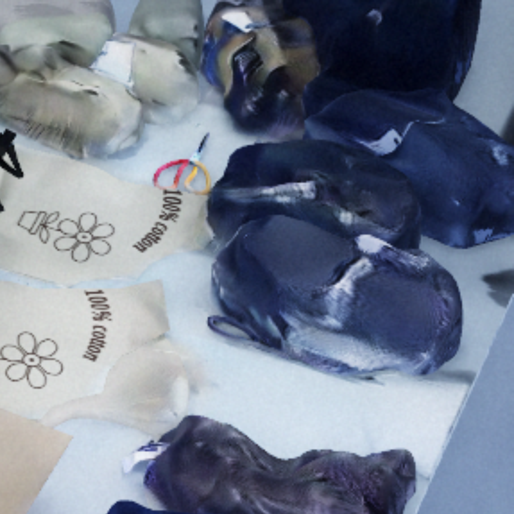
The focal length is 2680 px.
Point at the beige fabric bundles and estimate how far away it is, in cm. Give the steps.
Location: (29, 108)
Edges: (29, 137), (61, 54)
Size in the image = sqrt((61 - 29)^2 + (137 - 54)^2) = 89 px
Actual size: about 17.8 cm
Depth = focal length * actual size / size in the image = 2680 * 17.8 / 89 = 536.0 cm
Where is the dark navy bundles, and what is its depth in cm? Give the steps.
Location: (278, 262)
Edges: (211, 272), (461, 329)
Size in the image = sqrt((461 - 211)^2 + (329 - 272)^2) = 256 px
Actual size: about 46.4 cm
Depth = focal length * actual size / size in the image = 2680 * 46.4 / 256 = 485.8 cm
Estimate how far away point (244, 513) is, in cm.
439.6
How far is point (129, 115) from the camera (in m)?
5.16
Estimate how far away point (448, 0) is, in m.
5.21
